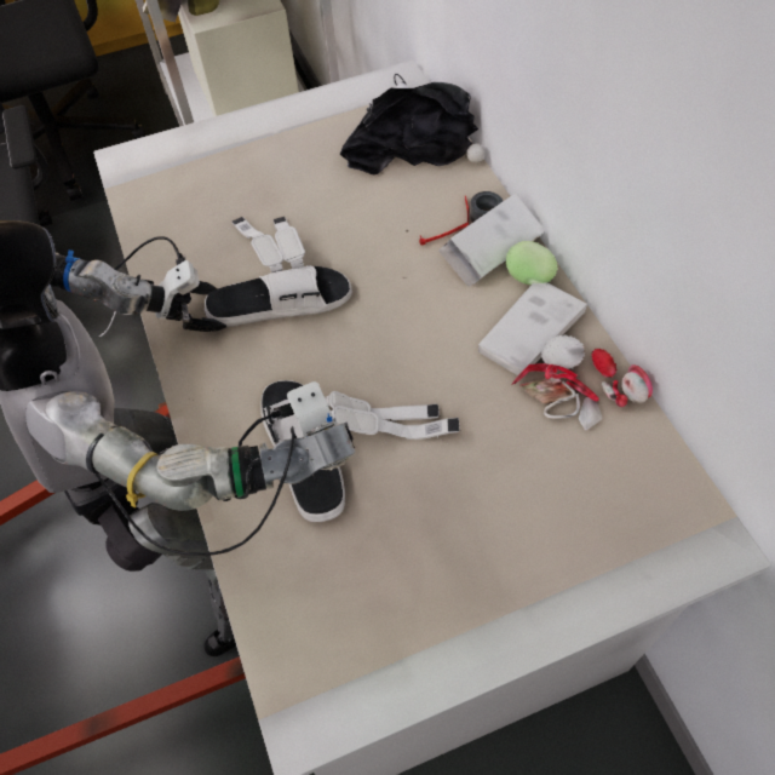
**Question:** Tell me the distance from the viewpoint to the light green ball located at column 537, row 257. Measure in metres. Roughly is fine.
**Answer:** 1.4 m.

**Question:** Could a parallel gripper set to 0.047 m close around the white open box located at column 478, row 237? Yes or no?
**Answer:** No.

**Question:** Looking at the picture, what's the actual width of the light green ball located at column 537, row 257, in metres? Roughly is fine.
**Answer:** 0.1 m.

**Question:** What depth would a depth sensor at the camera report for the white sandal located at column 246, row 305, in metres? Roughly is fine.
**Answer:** 1.4 m.

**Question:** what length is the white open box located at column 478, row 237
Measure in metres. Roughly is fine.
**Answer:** 0.2 m.

